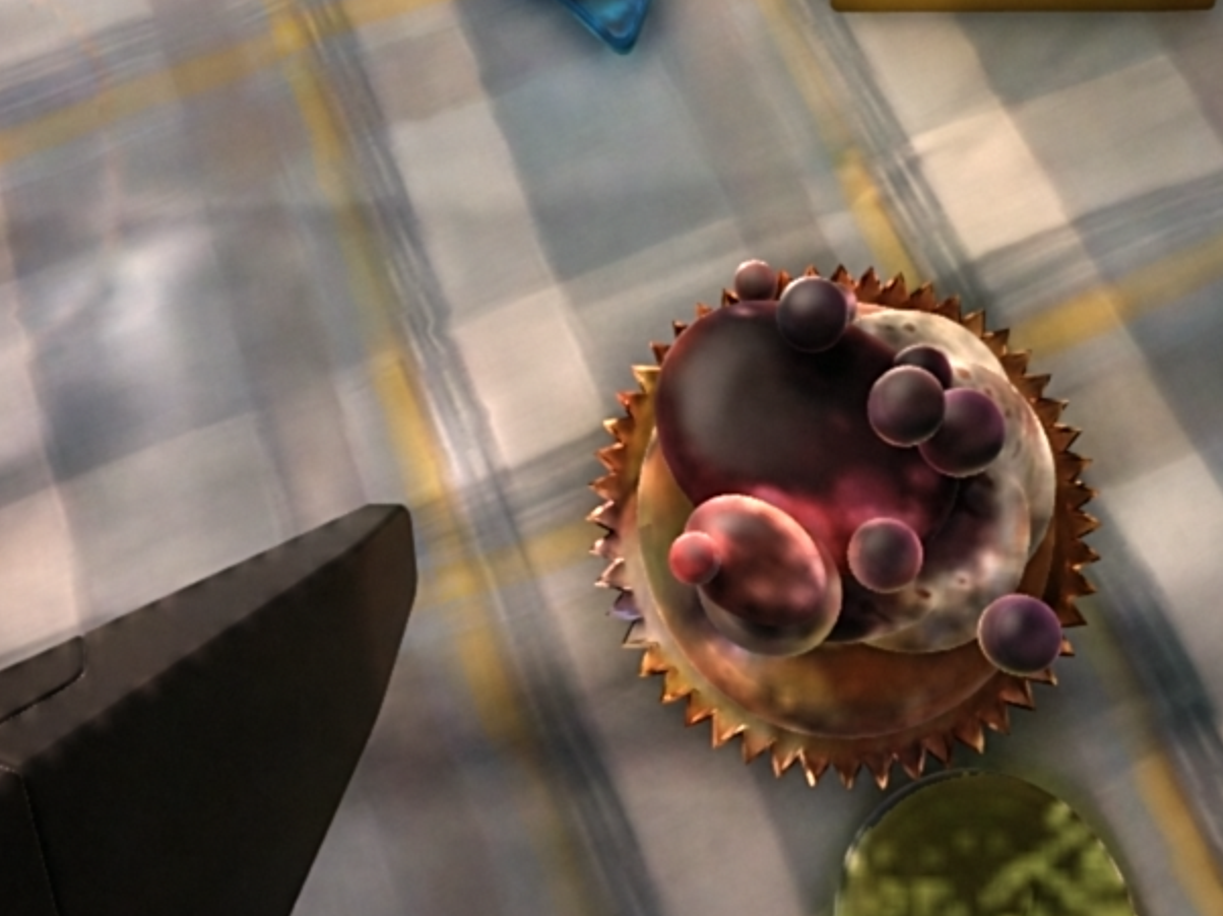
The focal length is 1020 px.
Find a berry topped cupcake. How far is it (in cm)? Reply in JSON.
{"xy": [758, 466], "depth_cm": 11.1}
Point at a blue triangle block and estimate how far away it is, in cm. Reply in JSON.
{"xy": [628, 9], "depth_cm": 19.1}
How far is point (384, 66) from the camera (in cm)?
19.4
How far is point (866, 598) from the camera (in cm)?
11.4
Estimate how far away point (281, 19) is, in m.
0.197
